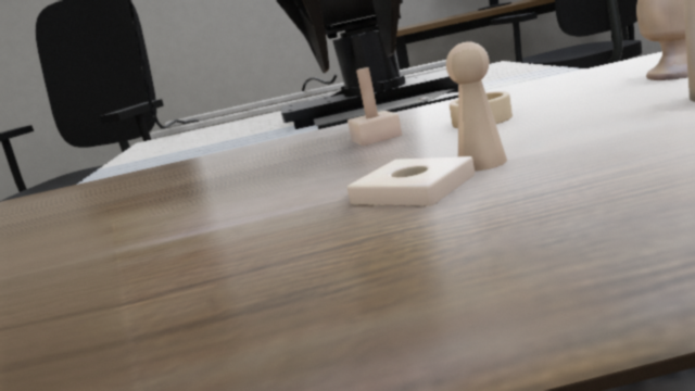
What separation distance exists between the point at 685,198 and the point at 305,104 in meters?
0.449

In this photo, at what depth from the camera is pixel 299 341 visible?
0.526 feet

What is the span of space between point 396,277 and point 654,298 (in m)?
0.074

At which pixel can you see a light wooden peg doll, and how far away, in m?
(475,138), 0.280 m

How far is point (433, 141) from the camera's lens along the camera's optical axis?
365 mm

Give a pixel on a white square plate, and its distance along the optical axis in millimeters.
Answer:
(431,178), 253 millimeters

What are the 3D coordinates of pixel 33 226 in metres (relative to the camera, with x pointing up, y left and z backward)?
(-0.020, 0.202, -0.373)

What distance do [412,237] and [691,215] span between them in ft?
0.301

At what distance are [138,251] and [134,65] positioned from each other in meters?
2.069

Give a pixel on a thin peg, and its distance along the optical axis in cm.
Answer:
(368, 98), 40.1 cm

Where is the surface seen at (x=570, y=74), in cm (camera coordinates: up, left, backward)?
(10.6, -19.5, -50.7)

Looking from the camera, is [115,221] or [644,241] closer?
[644,241]

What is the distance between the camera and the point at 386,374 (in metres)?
0.137

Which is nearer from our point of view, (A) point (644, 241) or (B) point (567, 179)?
(A) point (644, 241)

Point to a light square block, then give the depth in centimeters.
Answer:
(389, 123), 39.9 centimeters

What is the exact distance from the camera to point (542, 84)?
48.9 centimetres

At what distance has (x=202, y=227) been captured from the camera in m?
0.289

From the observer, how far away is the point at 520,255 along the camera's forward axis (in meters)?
0.183

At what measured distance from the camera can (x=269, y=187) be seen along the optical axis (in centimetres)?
34.0

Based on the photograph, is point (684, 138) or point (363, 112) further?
point (363, 112)

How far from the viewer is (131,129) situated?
2.202 meters
